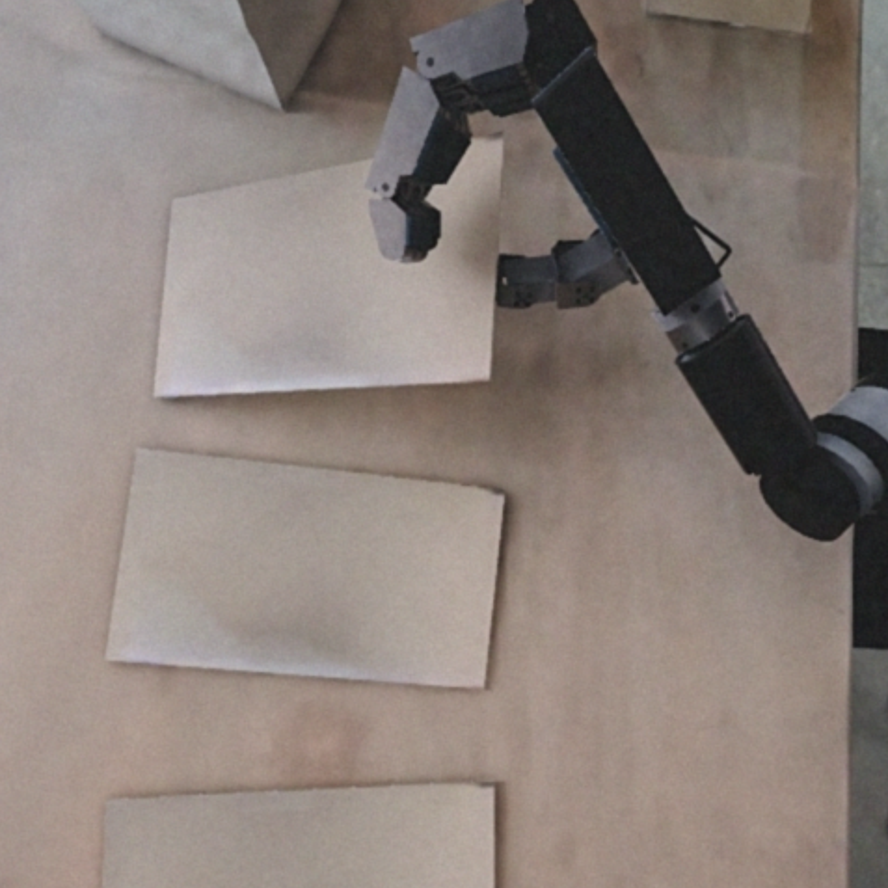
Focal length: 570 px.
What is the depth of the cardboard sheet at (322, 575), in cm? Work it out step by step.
Real size ≈ 31.1 cm
Opposite edges: (121, 554), (492, 593)
Apparent size = √((492 − 121)² + (593 − 554)²) = 373 px
Depth = focal length × real size / apparent size = 570 × 31.1 / 373 = 47.5 cm
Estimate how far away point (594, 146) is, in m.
0.271
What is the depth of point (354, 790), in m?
0.476
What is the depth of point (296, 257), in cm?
44.7
